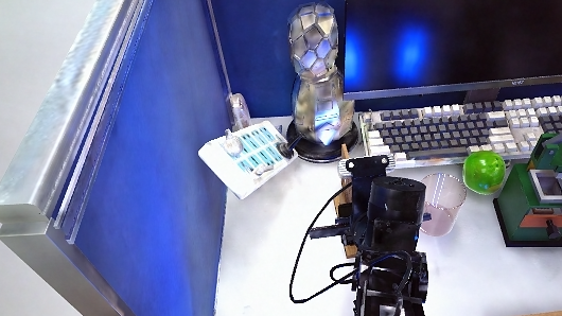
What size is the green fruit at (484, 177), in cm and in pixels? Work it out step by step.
Real size ≈ 7.9 cm
Edge pixels: (484, 150), (484, 194)
Size in the image = 194 - 150 = 44 px
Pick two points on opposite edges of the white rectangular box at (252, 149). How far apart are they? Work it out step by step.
Real size ≈ 9.8 cm
Edge pixels: (238, 130), (272, 175)
Size in the image = sqrt((272 - 238)^2 + (175 - 130)^2) = 56 px
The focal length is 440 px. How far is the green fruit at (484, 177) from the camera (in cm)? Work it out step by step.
Depth = focal length * real size / size in the image = 440 * 7.9 / 44 = 79.0 cm
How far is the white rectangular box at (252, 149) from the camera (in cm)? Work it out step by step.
Depth = focal length * real size / size in the image = 440 * 9.8 / 56 = 77.0 cm
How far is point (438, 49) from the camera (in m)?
0.703
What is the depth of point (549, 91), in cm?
97.3
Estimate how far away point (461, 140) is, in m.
0.865
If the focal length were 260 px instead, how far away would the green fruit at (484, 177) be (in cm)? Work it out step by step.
Depth = focal length * real size / size in the image = 260 * 7.9 / 44 = 46.7 cm
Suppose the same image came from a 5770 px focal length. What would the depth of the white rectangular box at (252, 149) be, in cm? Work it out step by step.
Depth = focal length * real size / size in the image = 5770 * 9.8 / 56 = 1009.8 cm
